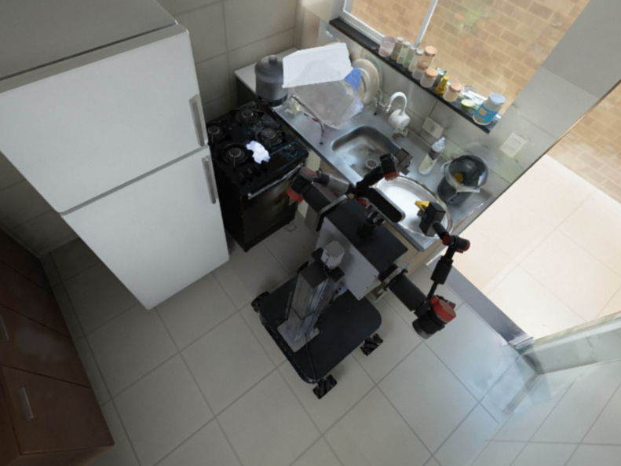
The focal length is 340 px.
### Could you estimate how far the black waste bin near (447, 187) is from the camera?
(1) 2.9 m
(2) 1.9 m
(2)

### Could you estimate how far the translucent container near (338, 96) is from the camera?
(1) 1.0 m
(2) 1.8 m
(2)

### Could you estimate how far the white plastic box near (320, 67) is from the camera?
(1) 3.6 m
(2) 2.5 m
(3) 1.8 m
(3)

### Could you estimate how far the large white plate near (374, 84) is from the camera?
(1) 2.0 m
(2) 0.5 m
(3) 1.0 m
(1)

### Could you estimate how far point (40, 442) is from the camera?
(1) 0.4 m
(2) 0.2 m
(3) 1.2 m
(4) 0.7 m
(3)

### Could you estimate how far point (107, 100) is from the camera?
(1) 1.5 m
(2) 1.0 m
(2)

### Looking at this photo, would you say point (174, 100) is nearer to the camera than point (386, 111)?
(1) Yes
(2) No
(1)

